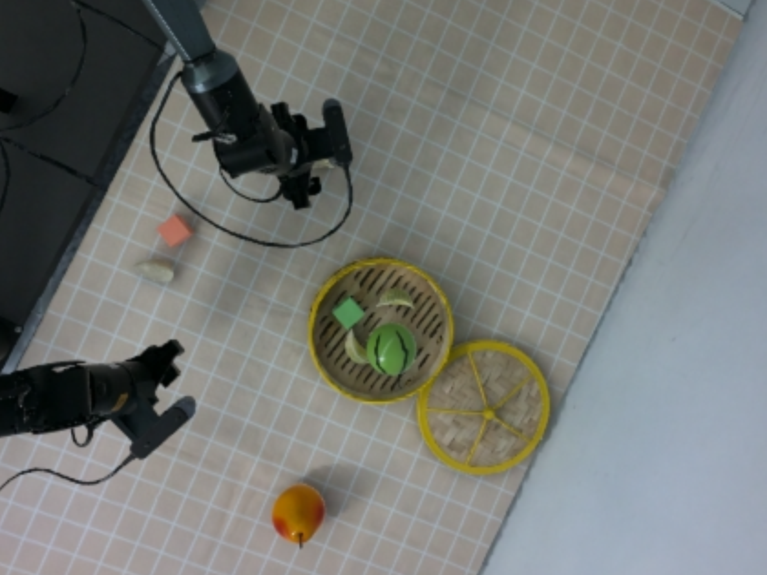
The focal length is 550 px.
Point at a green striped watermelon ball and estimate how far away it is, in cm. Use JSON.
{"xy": [388, 355], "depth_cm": 78.2}
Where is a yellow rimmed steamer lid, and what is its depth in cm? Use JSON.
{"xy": [479, 424], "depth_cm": 86.9}
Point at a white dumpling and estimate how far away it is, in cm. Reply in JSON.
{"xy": [152, 267], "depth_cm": 81.6}
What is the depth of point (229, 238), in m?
0.850
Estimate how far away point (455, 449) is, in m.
0.877
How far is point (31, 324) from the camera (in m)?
0.826
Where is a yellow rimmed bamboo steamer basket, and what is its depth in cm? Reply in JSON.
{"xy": [331, 371], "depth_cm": 84.6}
